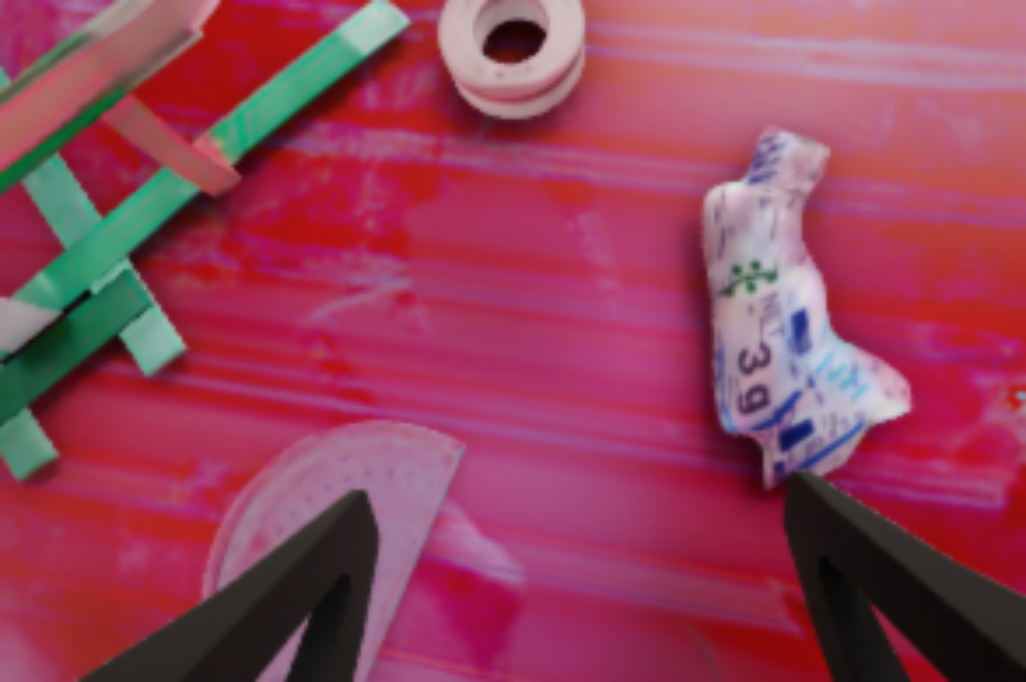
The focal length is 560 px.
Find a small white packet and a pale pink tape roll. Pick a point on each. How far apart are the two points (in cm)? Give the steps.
Small white packet: at (761, 316), depth ≈ 14.5 cm
Pale pink tape roll: at (530, 82), depth ≈ 15.8 cm
Offset in the image plane ≈ 9.0 cm
Depth offset = 15.8 - 14.5 = 1.3 cm
Distance = √(offset in the image plane² + depth offset²) = √(9.0² + 1.3²) = 9.1 cm
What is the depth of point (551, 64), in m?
0.158
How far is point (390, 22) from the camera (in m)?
0.172
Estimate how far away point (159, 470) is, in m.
0.173
